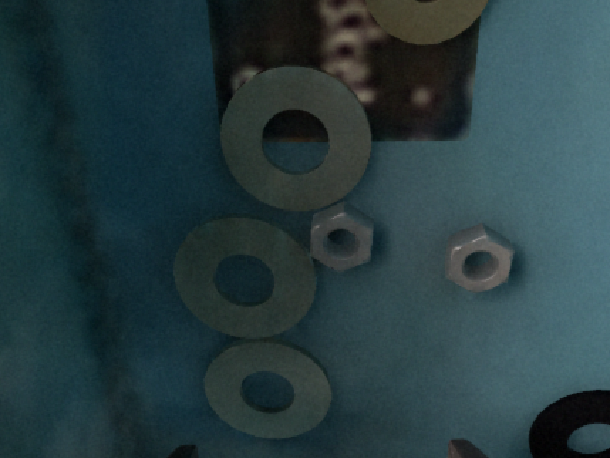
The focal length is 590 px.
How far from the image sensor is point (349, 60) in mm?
87

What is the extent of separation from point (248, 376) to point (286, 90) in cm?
5.9

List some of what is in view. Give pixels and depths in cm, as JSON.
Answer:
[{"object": "grey-green washer", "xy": [249, 144], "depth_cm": 9.3}, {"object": "small olive washer", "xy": [403, 20], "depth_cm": 8.2}, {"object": "small nut", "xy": [469, 239], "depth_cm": 9.4}, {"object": "black washer", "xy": [575, 413], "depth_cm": 11.1}]

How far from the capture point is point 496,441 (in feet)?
0.39

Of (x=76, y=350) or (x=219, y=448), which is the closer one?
(x=76, y=350)

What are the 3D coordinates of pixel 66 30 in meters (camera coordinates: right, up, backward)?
(-0.036, 0.030, -0.089)

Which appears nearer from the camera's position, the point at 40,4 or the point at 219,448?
the point at 40,4

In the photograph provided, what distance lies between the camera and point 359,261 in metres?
0.10

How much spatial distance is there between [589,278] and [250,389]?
67mm

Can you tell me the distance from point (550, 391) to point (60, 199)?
9.6 cm

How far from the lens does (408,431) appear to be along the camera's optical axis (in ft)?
0.40

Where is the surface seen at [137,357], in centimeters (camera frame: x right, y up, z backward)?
(-3.4, -2.6, -11.9)

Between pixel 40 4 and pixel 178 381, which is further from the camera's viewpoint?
pixel 178 381

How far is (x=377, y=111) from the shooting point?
3.54 inches

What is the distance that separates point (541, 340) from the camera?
0.11m

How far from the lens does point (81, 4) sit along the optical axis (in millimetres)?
87

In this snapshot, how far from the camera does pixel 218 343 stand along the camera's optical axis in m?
0.12

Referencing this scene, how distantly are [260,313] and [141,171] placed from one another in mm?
33
